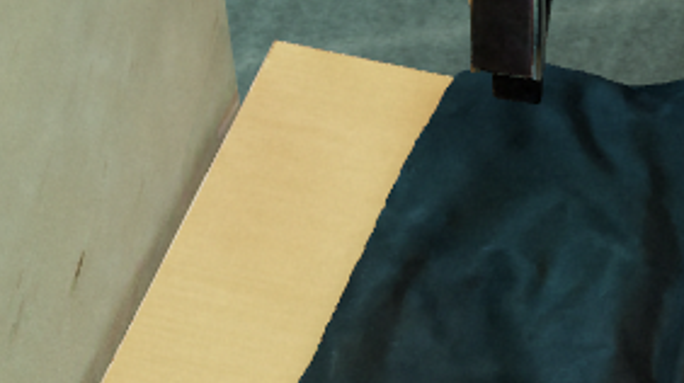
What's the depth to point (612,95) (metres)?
2.55

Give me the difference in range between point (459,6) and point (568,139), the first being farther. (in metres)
1.10

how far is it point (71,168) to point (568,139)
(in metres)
0.26

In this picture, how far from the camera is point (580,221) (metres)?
2.50

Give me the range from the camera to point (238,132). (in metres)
2.56

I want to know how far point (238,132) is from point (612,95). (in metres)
0.17

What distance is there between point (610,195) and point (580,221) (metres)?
0.02

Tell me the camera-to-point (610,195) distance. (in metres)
2.51

